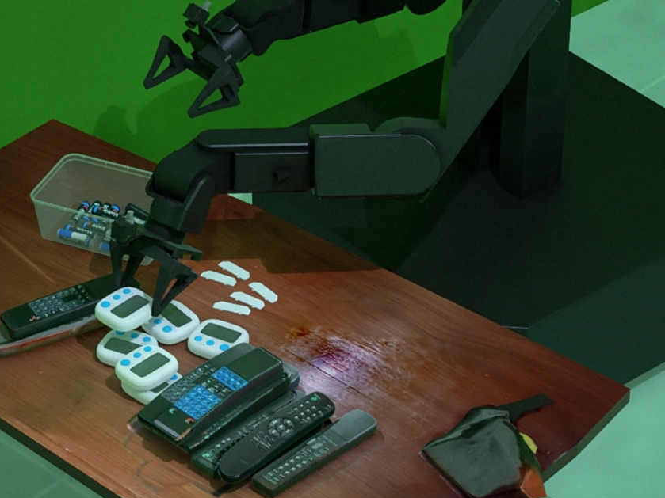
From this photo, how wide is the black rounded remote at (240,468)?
approx. 0.05 meters
